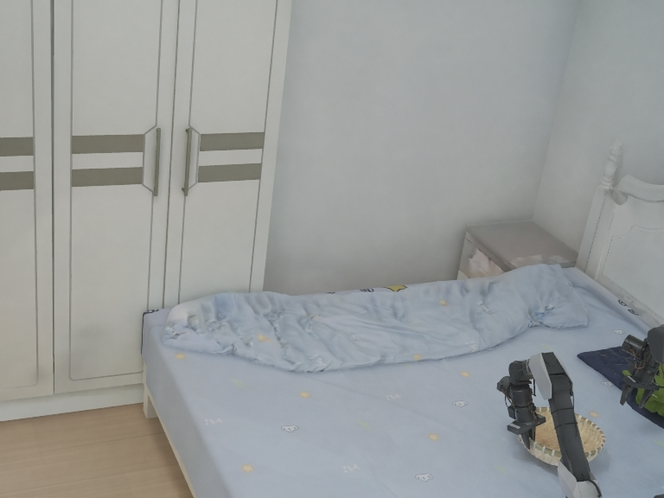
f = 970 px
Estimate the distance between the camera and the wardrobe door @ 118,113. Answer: 10.6 feet
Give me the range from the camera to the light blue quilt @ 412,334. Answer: 11.8 feet
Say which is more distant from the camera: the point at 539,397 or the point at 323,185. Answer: the point at 323,185
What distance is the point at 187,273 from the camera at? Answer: 11.8 feet
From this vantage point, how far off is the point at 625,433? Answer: 10.6 feet
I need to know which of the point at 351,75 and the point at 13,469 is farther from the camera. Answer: the point at 351,75
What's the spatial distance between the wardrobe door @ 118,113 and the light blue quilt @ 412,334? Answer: 4.4 feet
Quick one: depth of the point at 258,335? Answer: 11.2 feet
